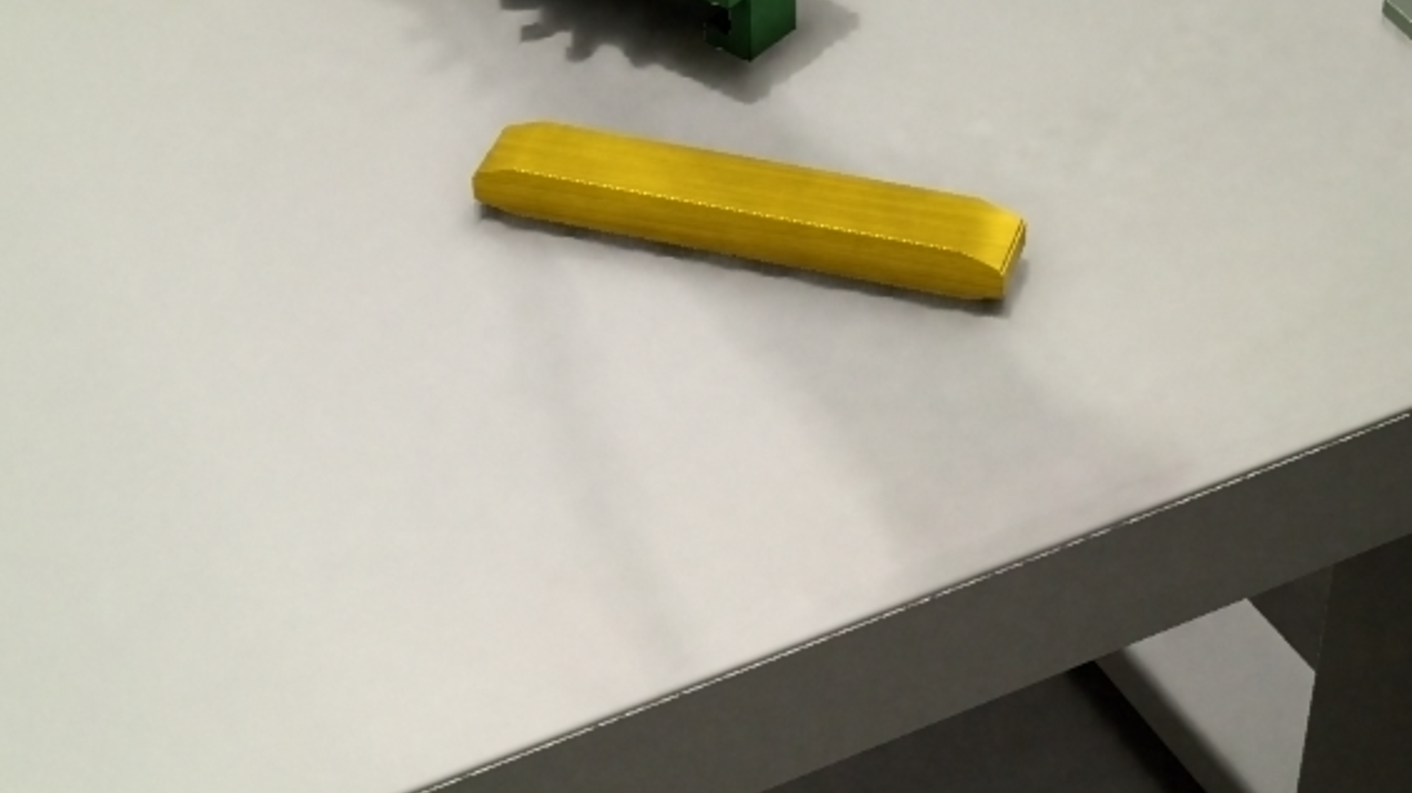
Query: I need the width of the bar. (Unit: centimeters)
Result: 1.5 centimeters
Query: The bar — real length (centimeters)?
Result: 8.0 centimeters
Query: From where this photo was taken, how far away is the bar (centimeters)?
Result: 42.4 centimeters
